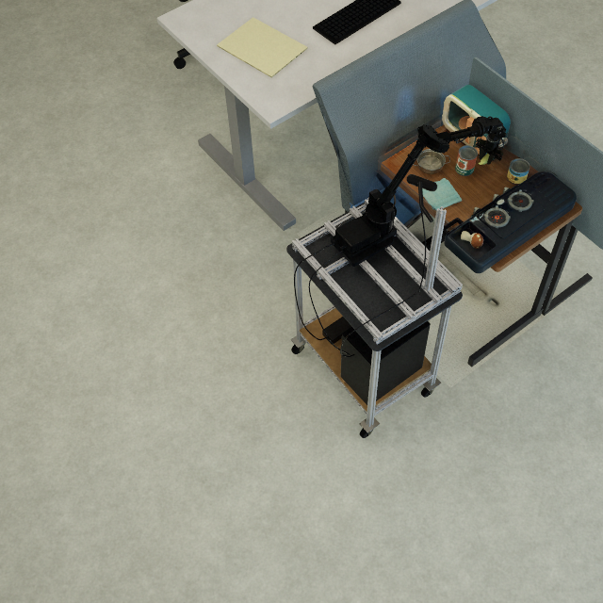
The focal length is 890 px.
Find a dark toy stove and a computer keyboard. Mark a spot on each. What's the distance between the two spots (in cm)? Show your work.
Dark toy stove: pixel (514, 207), depth ≈ 293.8 cm
Computer keyboard: pixel (342, 23), depth ≈ 346.8 cm
Difference across the image ≈ 94.9 cm
Depth difference = 346.8 − 293.8 = 53.0 cm
Total distance = √(difference across the image² + depth difference²) = √(94.9² + 53.0²) = 108.7 cm
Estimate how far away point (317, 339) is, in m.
3.292
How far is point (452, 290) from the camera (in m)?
2.819
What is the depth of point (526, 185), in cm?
300.4
